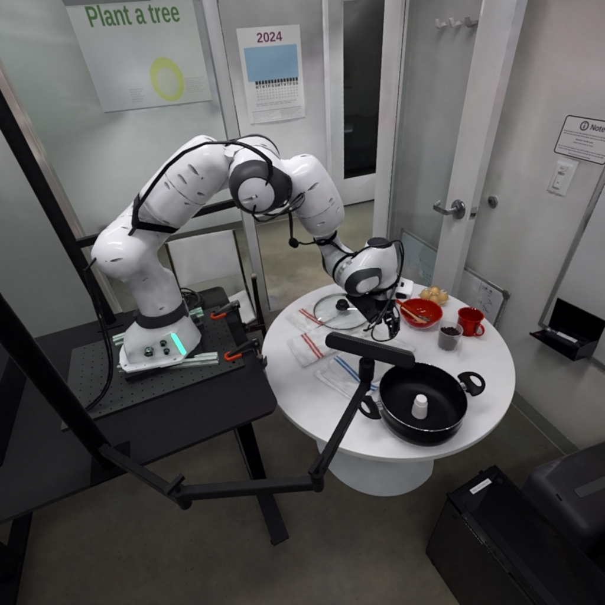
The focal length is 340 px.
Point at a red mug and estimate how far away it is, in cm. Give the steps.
Pixel: (469, 325)
Edge pixels: (470, 307), (470, 336)
Size in the image = 336 - 307 = 29 px
Actual size ~ 11.3 cm
Depth = focal length * actual size / size in the image = 340 * 11.3 / 29 = 132.5 cm
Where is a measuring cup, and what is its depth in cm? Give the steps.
Pixel: (445, 342)
Edge pixels: (449, 351), (452, 321)
Size in the image = sqrt((452 - 449)**2 + (351 - 321)**2) = 30 px
Actual size ~ 10.9 cm
Depth = focal length * actual size / size in the image = 340 * 10.9 / 30 = 123.5 cm
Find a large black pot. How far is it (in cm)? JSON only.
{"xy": [399, 387], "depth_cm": 112.4}
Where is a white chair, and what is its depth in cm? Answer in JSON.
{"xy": [200, 249], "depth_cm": 217.3}
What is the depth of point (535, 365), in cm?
166.2
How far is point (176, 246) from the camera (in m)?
2.115
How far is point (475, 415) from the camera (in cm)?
103.5
